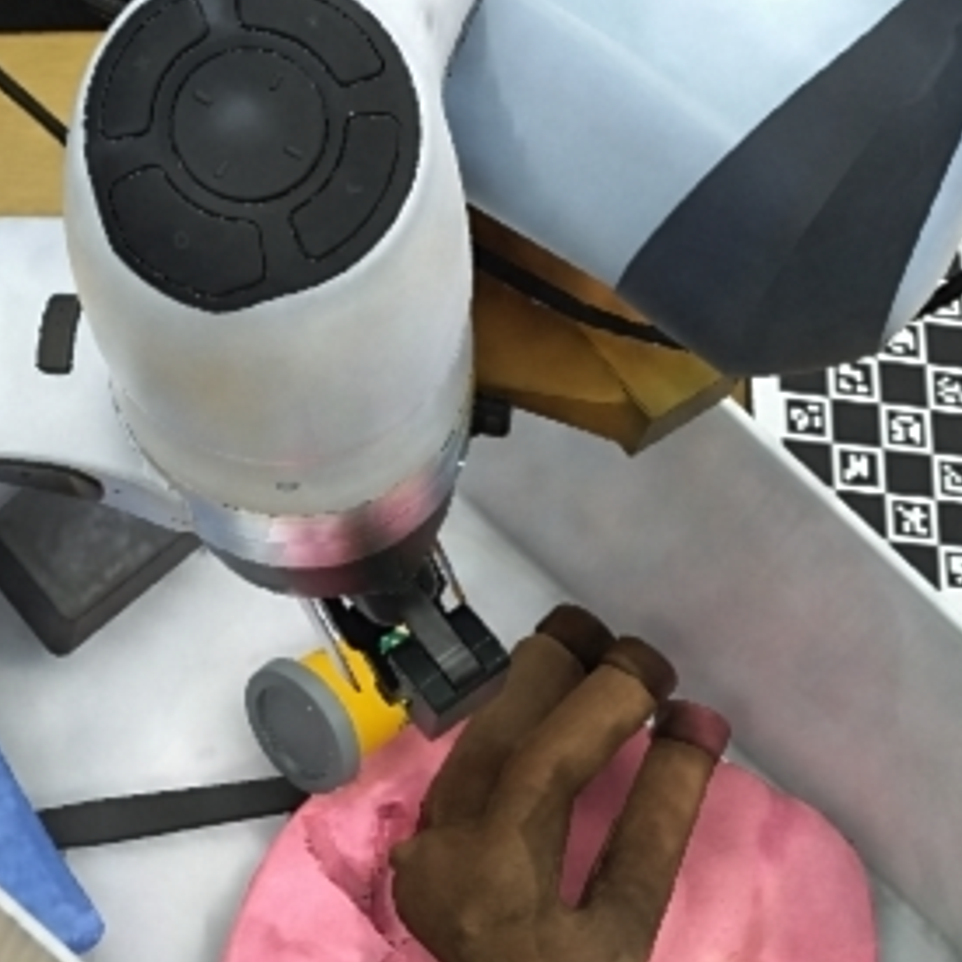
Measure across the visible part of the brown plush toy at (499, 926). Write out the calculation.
Actual size ≈ 8.6 cm
Opposite edges: (395, 907), (649, 955)
Size in pixels = √((649 - 395)² + (955 - 907)²) = 258 px
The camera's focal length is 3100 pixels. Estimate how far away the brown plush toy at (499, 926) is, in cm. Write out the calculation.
Depth = focal length · actual size / size in pixels = 3100 · 8.6 / 258 = 103.3 cm
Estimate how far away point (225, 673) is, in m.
1.073
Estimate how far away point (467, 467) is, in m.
1.114
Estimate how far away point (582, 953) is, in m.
1.022
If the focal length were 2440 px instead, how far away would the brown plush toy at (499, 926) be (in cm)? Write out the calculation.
Depth = focal length · actual size / size in pixels = 2440 · 8.6 / 258 = 81.3 cm
